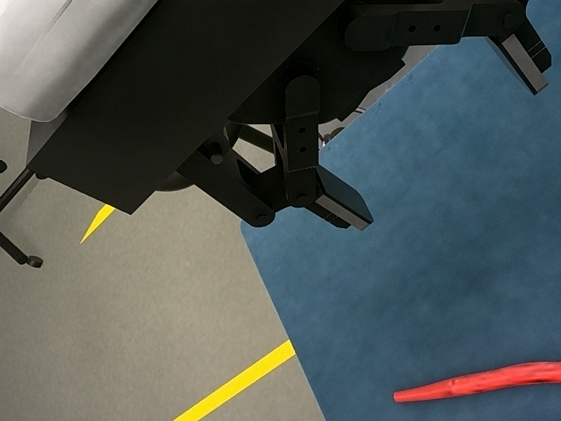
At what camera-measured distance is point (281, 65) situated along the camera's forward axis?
0.185m

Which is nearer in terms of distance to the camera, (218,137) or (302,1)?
(302,1)

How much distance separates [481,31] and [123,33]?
0.146 m

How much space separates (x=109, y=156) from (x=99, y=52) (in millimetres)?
29

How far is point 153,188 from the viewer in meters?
0.122

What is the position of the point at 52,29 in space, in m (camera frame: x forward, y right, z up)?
(0.083, -0.034, 0.027)

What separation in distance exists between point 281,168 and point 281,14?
0.138 m

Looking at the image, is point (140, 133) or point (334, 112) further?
point (334, 112)

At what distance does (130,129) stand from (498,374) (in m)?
0.390

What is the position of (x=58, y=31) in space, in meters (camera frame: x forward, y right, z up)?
(0.083, -0.033, 0.027)

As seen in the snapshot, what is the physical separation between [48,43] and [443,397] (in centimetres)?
43.3

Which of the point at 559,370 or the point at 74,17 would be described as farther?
the point at 559,370

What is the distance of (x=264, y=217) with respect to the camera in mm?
232

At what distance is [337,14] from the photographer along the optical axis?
0.176 meters

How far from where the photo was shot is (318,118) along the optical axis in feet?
0.672

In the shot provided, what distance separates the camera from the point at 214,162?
206 mm

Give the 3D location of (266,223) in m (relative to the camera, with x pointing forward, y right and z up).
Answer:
(0.236, -0.006, -0.005)

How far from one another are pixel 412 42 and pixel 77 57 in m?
0.127

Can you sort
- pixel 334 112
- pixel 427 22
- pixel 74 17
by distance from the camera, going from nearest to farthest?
1. pixel 74 17
2. pixel 427 22
3. pixel 334 112

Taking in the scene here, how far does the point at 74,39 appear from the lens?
0.279 ft

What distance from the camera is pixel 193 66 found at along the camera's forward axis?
0.341ft

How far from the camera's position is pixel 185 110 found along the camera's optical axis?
0.110 m

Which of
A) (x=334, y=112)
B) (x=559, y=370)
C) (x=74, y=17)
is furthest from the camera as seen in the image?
(x=559, y=370)
